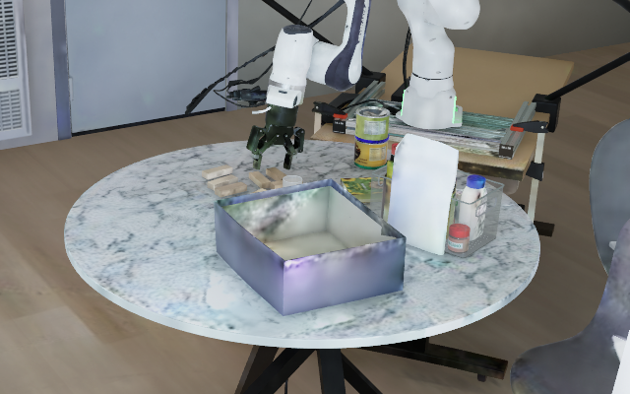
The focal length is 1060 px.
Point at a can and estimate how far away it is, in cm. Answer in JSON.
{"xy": [376, 159], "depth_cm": 265.0}
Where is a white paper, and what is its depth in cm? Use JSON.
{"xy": [425, 189], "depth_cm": 220.6}
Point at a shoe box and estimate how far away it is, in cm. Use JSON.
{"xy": [310, 262], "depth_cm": 193.7}
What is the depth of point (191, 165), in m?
2.635
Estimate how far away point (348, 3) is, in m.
2.487
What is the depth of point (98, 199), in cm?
242.2
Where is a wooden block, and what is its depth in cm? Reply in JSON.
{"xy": [222, 170], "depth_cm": 257.7}
